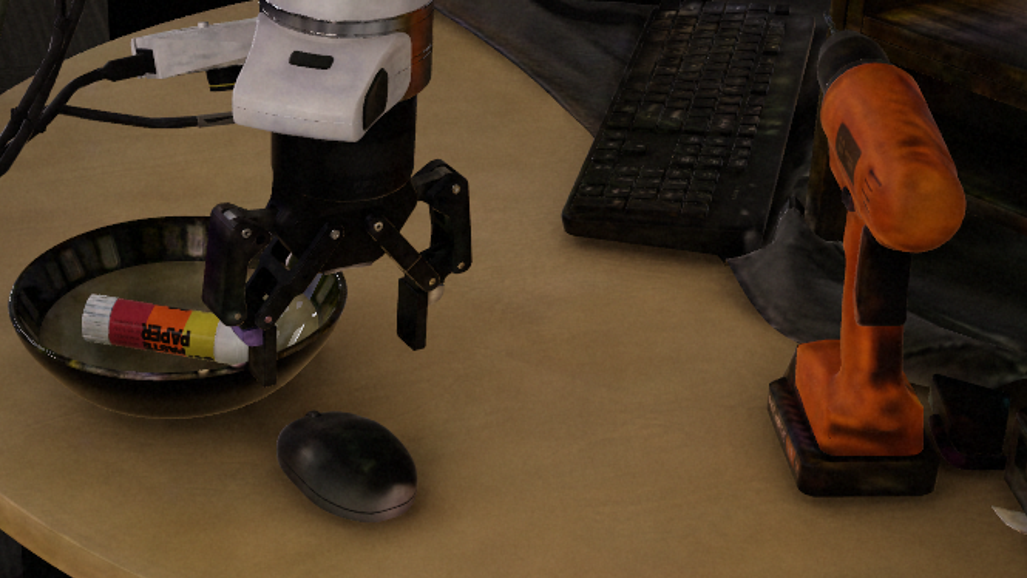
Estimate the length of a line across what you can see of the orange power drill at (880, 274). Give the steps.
Actual size ≈ 21.6 cm
Opposite edges: (868, 455), (896, 66)
Size in the image = √((896 - 868)² + (455 - 66)²) = 390 px
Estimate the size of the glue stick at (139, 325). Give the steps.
Actual size ≈ 8.2 cm
Opposite edges: (83, 316), (214, 337)
Size in the image = √((214 - 83)² + (337 - 316)²) = 133 px
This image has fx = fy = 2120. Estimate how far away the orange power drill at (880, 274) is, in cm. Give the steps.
Depth = focal length × actual size / size in the image = 2120 × 21.6 / 390 = 117.4 cm
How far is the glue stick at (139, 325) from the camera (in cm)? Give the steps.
Depth = focal length × actual size / size in the image = 2120 × 8.2 / 133 = 130.7 cm
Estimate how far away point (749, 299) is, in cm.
139.1
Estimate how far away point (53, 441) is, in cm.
122.6
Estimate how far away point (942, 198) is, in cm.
109.0
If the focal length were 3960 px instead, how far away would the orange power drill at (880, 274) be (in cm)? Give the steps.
Depth = focal length × actual size / size in the image = 3960 × 21.6 / 390 = 219.3 cm
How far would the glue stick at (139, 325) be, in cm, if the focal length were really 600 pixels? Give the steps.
Depth = focal length × actual size / size in the image = 600 × 8.2 / 133 = 37.0 cm
